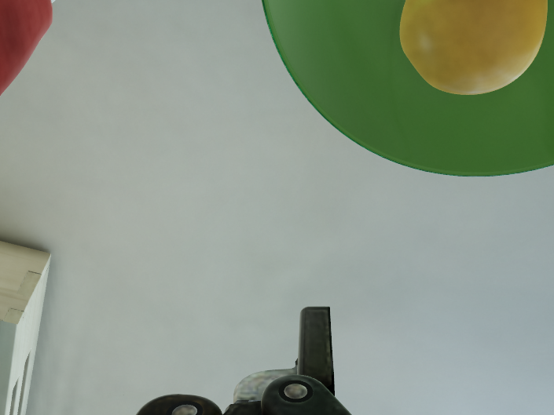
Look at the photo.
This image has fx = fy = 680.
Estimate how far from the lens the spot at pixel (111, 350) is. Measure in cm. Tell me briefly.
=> The camera depth at the spot at pixel (111, 350) is 42.6cm.
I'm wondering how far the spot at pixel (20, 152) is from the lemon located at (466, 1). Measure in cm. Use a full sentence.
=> Going straight from the lemon located at (466, 1) to the spot at pixel (20, 152) covers 22.5cm.
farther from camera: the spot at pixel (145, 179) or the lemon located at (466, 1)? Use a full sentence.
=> Of the spot at pixel (145, 179) and the lemon located at (466, 1), the camera is farther from the spot at pixel (145, 179).
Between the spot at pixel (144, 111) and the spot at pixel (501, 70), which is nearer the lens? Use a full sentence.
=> Between the spot at pixel (501, 70) and the spot at pixel (144, 111), the one closer to the camera is the spot at pixel (501, 70).
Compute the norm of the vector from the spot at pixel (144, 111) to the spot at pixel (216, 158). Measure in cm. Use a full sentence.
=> A straight line from the spot at pixel (144, 111) to the spot at pixel (216, 158) would be 4.2cm long.
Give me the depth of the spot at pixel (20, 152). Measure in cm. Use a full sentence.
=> From where the picture was taken, the spot at pixel (20, 152) is about 34.5cm away.
